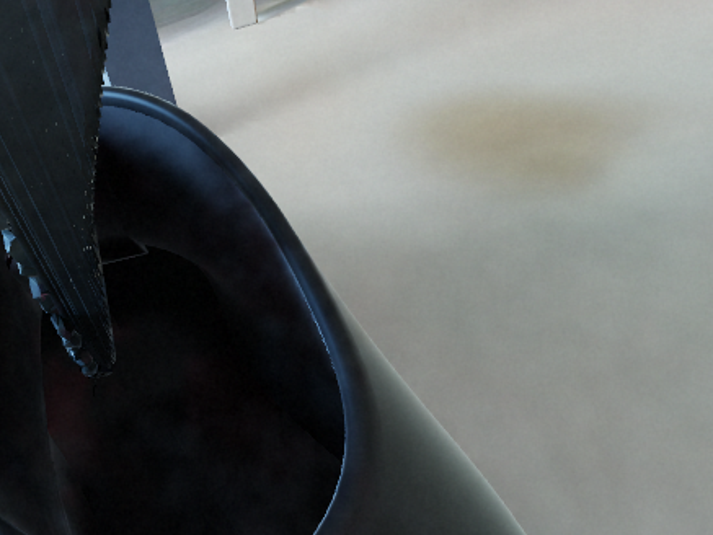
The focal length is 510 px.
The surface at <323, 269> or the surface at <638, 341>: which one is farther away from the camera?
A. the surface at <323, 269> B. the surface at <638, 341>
A
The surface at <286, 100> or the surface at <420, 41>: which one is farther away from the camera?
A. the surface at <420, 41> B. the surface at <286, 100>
A
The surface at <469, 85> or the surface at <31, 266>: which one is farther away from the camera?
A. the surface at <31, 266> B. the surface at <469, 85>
B
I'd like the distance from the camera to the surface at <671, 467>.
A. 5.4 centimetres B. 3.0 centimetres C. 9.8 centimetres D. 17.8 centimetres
D
